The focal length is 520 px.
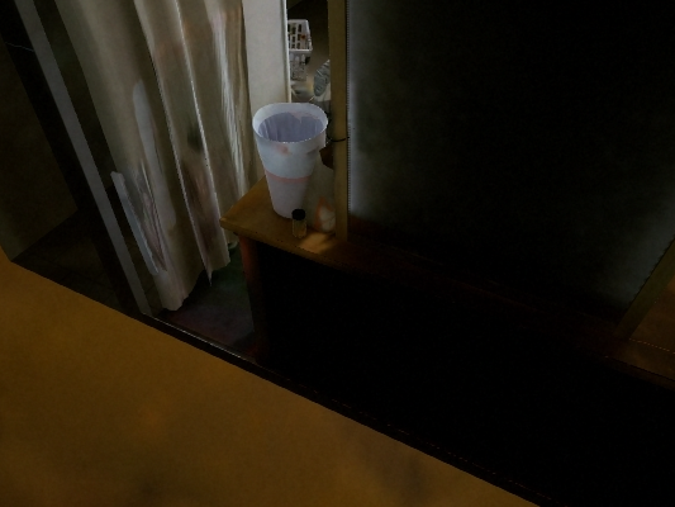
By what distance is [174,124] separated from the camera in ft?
6.769

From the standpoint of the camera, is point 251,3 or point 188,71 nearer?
point 188,71

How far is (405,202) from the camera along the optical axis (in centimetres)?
149.4

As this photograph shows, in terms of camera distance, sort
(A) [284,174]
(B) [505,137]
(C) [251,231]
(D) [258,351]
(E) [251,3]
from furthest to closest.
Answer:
(E) [251,3] → (D) [258,351] → (C) [251,231] → (A) [284,174] → (B) [505,137]

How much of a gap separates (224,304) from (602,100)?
2.044 metres

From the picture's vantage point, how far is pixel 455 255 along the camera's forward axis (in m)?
1.548

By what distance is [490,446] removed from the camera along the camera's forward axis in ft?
6.490

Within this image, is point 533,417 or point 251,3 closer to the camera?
point 533,417

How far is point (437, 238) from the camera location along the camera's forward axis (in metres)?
1.536

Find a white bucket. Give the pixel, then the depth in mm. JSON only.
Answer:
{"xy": [285, 195], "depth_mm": 1725}

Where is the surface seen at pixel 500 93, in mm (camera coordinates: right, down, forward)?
(357, -349, 1138)

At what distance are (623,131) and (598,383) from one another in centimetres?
78.1

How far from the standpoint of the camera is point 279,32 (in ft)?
9.389

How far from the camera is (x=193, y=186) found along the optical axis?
2299 mm

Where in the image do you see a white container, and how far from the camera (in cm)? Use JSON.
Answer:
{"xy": [291, 156], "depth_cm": 158.9}

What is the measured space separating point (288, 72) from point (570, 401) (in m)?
2.318

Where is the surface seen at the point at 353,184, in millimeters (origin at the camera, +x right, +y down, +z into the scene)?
(49, -203, 1542)

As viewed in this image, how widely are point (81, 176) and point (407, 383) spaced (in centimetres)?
144.8

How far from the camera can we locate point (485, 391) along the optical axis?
5.815 ft
